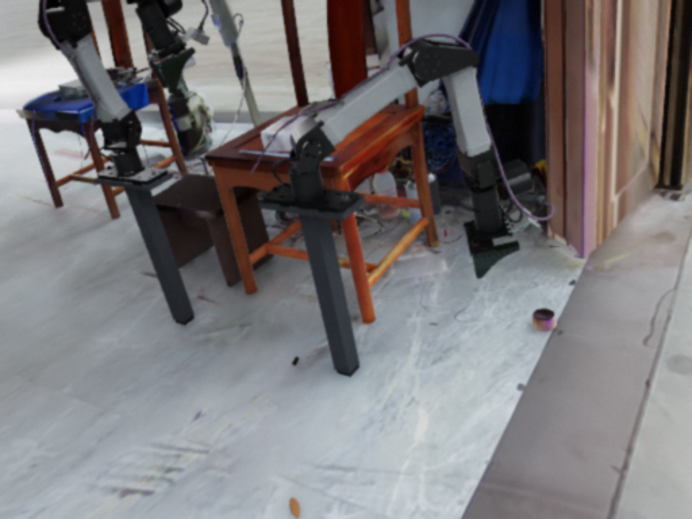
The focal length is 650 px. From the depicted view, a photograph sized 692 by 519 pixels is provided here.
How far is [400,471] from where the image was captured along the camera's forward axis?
48.41 inches

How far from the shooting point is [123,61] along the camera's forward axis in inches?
105.63

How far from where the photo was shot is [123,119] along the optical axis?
59.99 inches

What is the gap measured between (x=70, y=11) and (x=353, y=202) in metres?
0.727

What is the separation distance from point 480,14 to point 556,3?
29.5cm

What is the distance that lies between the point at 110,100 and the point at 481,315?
1013 mm

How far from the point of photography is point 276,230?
2.202m

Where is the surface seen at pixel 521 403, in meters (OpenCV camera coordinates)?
(0.355, 0.292, 1.320)

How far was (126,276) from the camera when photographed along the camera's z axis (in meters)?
2.115

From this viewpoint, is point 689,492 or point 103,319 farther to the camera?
point 103,319

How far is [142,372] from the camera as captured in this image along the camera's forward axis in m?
1.649

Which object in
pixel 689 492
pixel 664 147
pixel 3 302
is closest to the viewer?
pixel 689 492

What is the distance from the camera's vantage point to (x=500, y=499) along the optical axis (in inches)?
44.71

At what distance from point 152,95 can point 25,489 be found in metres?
1.693

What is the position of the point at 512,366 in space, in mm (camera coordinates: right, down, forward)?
(363, 234, 1416)

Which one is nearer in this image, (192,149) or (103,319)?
(103,319)

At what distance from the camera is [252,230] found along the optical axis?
1.950 m
